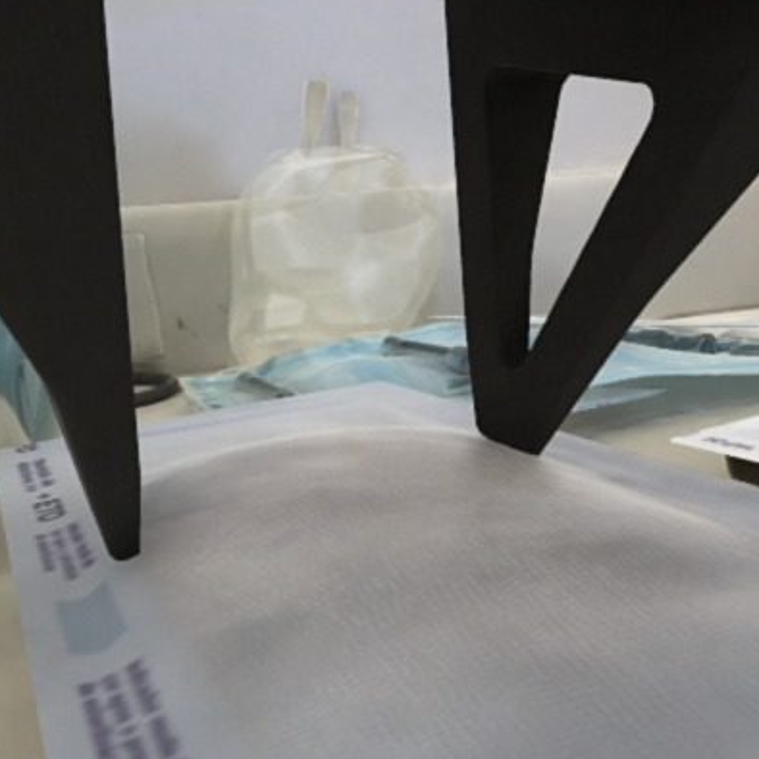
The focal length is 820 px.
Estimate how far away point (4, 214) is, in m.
0.07
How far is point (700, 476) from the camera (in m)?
0.13
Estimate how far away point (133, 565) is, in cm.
10.6
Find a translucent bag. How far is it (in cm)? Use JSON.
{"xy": [374, 261], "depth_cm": 50.0}
